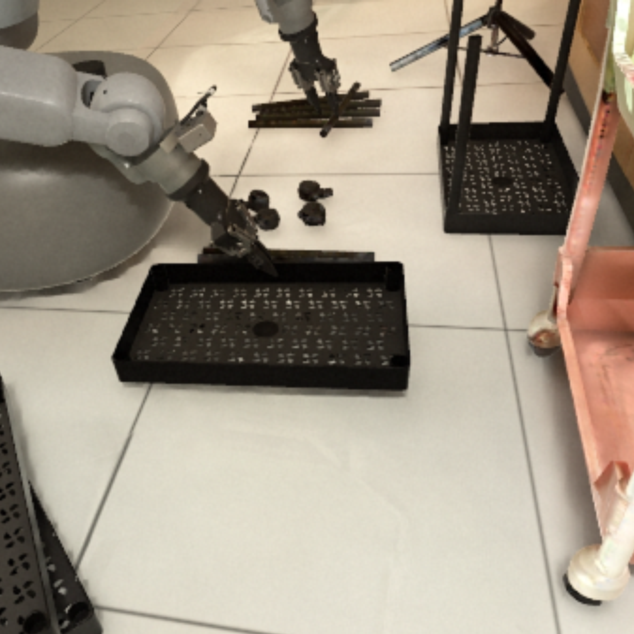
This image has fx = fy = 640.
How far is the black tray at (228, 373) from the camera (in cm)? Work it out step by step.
Physical size ≈ 37.7 cm
Edges: (124, 326), (407, 326)
Size in the image = 407 − 124 = 283 px
Depth = focal length × physical size ÷ size in the image = 640 × 37.7 ÷ 283 = 85.3 cm
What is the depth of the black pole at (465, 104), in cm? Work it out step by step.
Physical size ≈ 26.3 cm
Edges: (451, 212), (475, 34)
Size in the image = √((475 − 451)² + (212 − 34)²) = 180 px
Depth = focal length × physical size ÷ size in the image = 640 × 26.3 ÷ 180 = 93.5 cm
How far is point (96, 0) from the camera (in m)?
2.74
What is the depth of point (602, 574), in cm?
51.4
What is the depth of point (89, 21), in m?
2.46
